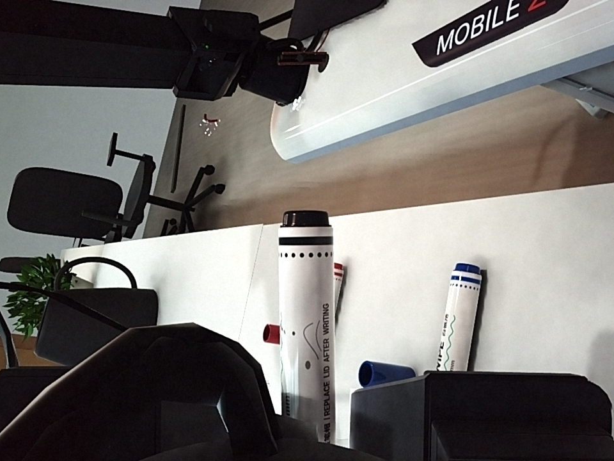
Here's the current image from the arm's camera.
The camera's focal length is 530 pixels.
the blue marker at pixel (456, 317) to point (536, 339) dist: 41 mm
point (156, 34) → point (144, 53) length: 20 mm
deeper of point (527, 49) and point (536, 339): point (527, 49)
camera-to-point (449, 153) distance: 1506 mm
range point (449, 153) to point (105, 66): 1197 mm
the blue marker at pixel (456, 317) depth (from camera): 266 mm
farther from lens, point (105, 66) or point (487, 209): point (105, 66)
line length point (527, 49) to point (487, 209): 99 mm
